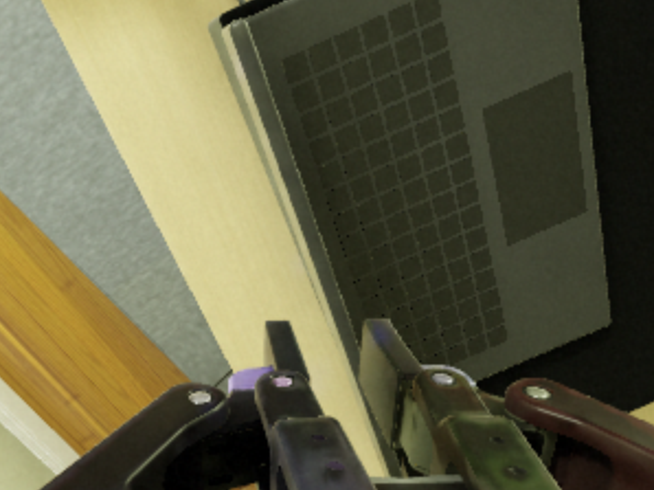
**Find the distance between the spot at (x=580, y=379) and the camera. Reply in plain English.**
The spot at (x=580, y=379) is at a depth of 57.7 cm.

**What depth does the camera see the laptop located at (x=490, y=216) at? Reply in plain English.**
The laptop located at (x=490, y=216) has a depth from the camera of 48.0 cm.

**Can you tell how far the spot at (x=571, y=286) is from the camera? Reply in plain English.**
The range from the camera to the spot at (x=571, y=286) is 52.2 cm.

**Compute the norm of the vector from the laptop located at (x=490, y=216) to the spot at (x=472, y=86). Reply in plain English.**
Measured point to point, the laptop located at (x=490, y=216) and the spot at (x=472, y=86) are 9.8 cm apart.

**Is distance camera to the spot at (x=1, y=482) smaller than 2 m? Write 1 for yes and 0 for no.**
1

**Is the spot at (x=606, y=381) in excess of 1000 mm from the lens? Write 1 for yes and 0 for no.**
0

